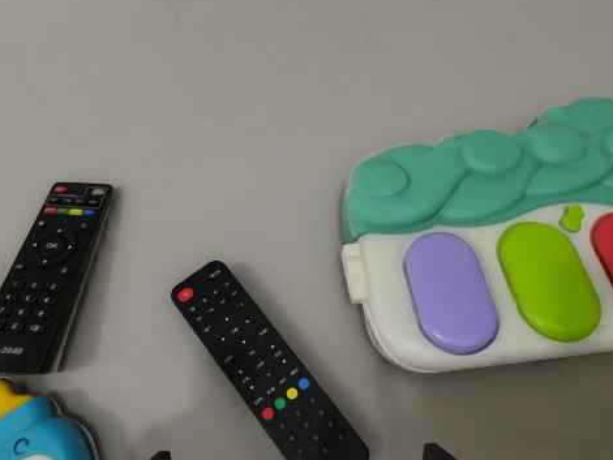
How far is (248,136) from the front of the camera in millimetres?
313

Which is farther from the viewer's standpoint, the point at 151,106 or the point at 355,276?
the point at 151,106

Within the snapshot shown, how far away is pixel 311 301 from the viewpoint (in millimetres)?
245

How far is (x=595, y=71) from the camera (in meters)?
0.361

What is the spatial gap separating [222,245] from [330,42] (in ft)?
0.753

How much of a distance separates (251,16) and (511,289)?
0.342m

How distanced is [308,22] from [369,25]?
0.194ft

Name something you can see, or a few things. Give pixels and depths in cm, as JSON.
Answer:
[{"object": "toy piano", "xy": [570, 186], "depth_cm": 25.8}, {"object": "black remote", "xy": [300, 418], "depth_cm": 19.2}]

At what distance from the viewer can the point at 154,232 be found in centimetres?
26.6

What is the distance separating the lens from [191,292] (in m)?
0.223

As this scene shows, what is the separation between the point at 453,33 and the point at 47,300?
1.345 ft

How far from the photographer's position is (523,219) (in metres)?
0.252

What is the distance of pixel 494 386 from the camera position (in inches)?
8.81

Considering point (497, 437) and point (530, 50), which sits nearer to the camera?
point (497, 437)

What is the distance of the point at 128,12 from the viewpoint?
383 mm

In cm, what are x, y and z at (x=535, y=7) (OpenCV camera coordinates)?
(22.2, -21.2, 40.2)

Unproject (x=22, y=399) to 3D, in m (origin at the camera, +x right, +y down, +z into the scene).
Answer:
(-0.164, 0.099, 0.191)

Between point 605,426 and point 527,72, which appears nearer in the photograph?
point 605,426
